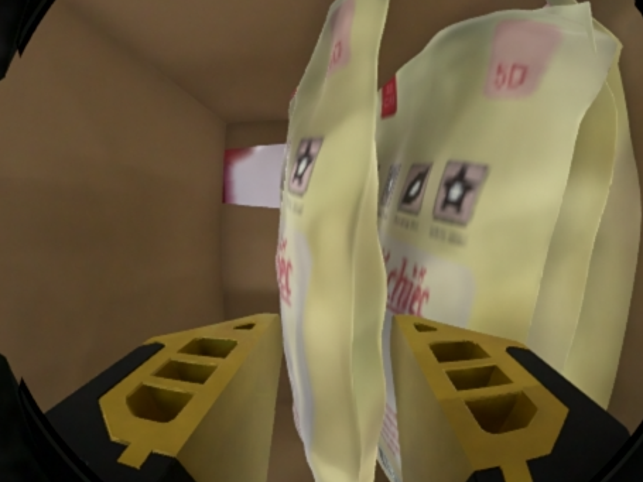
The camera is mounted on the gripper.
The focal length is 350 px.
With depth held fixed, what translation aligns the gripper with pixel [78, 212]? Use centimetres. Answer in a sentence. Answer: For the TCP to aim directly at pixel [78, 212], the required in-plane correction is 8.9cm to the left and 3.0cm up.
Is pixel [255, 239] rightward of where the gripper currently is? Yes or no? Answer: No
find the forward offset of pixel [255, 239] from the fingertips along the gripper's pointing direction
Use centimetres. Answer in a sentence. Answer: Along where the gripper points, the separation between its tips and pixel [255, 239] is 13.0cm.
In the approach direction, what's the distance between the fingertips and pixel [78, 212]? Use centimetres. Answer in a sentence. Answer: Pixel [78, 212] lies ahead of the gripper tips, along the gripper axis, by 1.4cm.
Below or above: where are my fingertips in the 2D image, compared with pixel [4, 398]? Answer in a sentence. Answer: In the 2D image, the fingertips are above pixel [4, 398].
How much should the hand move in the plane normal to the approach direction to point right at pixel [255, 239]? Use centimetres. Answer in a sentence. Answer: The in-plane displacement from the gripper axis to pixel [255, 239] amounts to 5.8cm to the left and 4.3cm down.
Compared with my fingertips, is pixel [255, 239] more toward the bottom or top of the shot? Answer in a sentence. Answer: Pixel [255, 239] is nearer the top of the shot than the fingertips.
